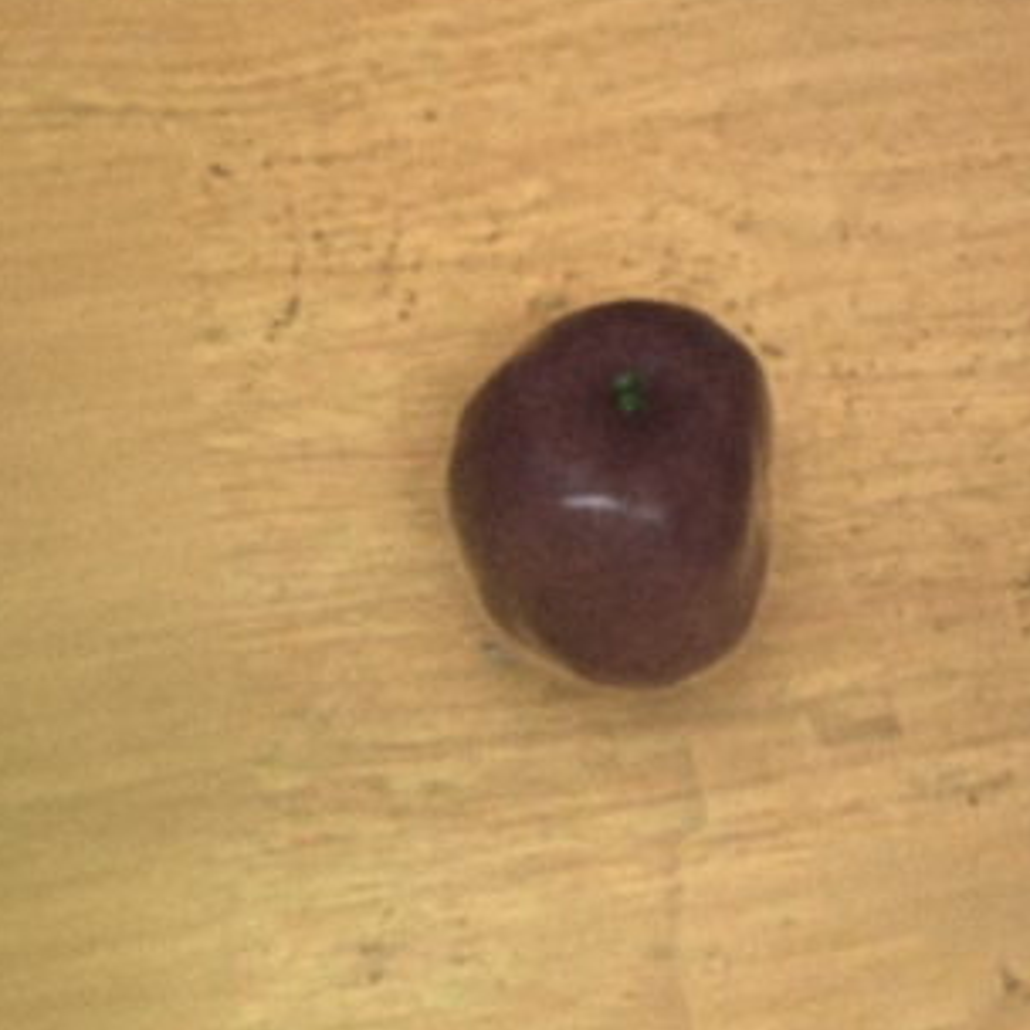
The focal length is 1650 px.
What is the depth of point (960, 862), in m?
0.283
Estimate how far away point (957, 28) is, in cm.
39.1
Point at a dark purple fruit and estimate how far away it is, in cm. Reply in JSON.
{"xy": [655, 408], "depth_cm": 26.3}
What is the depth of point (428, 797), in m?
0.285
